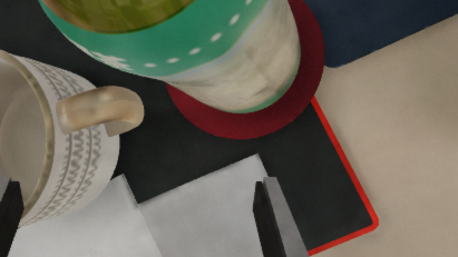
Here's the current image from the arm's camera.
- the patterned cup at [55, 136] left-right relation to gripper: left
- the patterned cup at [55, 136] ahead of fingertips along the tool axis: 5 cm
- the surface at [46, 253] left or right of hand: left
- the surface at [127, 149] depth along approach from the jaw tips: 11 cm
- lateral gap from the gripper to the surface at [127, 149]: left: 1 cm
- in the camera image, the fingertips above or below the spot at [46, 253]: above
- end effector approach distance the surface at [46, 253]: 8 cm
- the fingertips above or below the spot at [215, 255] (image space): above
